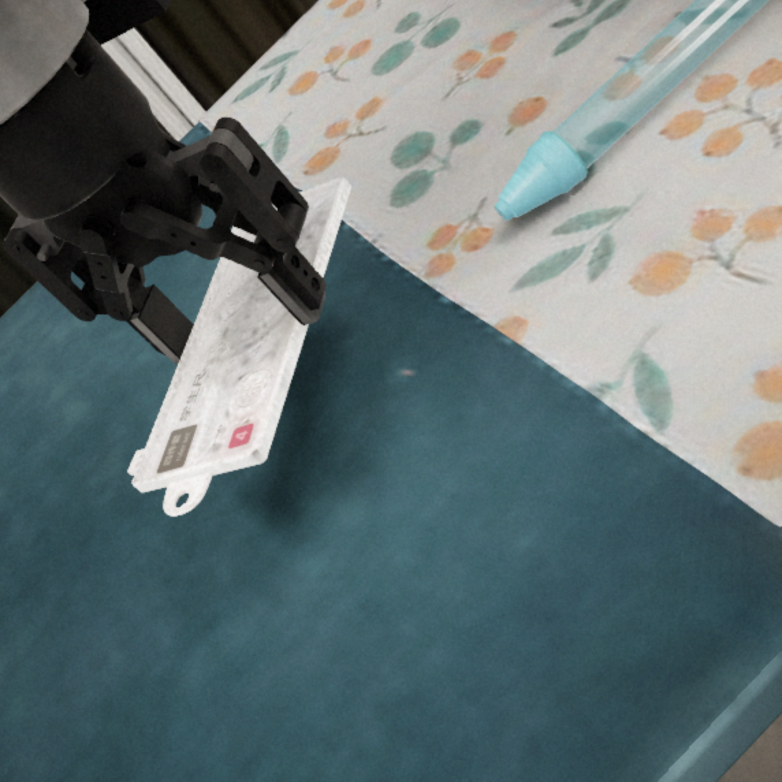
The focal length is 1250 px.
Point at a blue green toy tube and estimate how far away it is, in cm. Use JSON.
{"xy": [522, 194], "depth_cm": 64.5}
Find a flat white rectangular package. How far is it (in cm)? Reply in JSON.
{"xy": [201, 409], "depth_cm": 57.7}
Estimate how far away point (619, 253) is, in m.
0.602
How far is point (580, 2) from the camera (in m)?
0.780
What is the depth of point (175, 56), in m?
1.316
